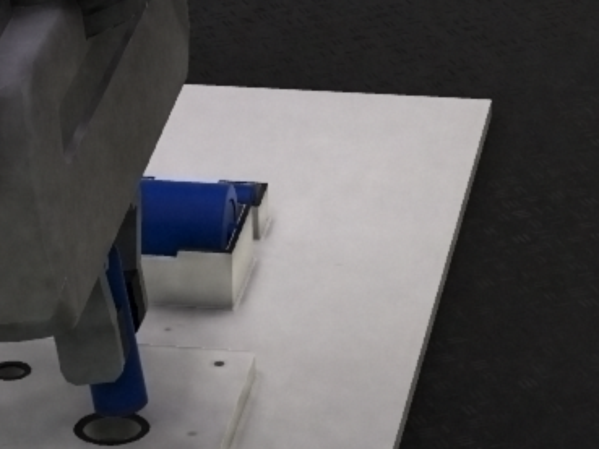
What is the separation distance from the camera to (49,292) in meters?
1.009

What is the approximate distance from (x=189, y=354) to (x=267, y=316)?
50mm

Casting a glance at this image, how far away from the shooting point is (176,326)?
1.213m

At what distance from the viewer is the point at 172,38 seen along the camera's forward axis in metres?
1.167

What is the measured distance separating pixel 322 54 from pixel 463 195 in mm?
150

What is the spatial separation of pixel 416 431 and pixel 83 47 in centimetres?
17.9

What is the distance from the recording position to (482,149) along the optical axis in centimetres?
135.2

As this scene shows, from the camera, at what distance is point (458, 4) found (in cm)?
147.8

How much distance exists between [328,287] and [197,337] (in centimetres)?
5.4

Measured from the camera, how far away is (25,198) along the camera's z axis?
1.002 metres

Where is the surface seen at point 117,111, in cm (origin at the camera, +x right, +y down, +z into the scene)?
(-5.1, -3.2, 108.9)

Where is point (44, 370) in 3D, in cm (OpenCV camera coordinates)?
(-7.7, 4.4, 116.7)

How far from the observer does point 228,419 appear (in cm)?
113.7

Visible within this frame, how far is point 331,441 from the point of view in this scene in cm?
114.2

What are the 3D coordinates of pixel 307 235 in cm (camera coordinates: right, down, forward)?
(0.3, 0.4, 127.3)

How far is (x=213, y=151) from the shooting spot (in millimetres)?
1336
